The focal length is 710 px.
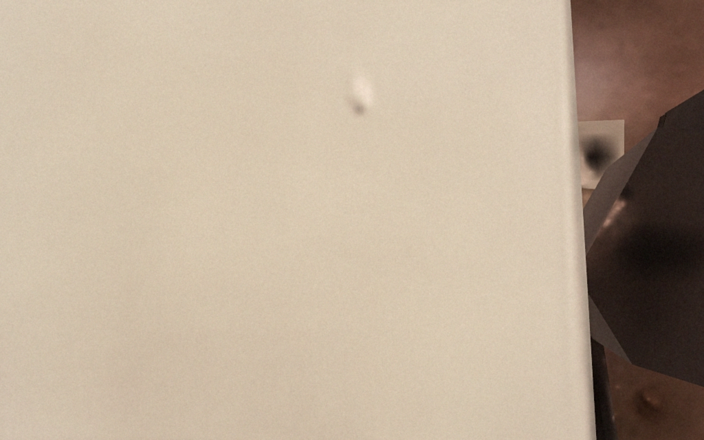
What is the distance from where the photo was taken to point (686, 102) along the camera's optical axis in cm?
69.0

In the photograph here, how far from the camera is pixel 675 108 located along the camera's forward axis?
28.28 inches

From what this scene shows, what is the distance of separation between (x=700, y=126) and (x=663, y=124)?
0.376 ft

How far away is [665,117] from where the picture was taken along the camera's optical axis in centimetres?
74.4

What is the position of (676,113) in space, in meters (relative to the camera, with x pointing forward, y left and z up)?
(0.713, -0.327, 0.108)

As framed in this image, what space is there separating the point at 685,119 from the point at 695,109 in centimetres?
2.2

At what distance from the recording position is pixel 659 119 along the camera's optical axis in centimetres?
76.1

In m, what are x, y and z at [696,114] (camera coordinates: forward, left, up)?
(0.652, -0.318, 0.097)

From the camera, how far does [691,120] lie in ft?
2.17

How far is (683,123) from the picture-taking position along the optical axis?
68.1 centimetres

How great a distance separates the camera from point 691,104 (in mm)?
672

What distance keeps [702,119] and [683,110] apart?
0.06 metres

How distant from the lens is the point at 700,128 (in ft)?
2.07

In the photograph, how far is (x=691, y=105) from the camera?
67.1 cm

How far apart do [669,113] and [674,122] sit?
0.089ft

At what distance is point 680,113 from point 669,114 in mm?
35

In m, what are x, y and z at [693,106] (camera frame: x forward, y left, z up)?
(0.666, -0.322, 0.107)
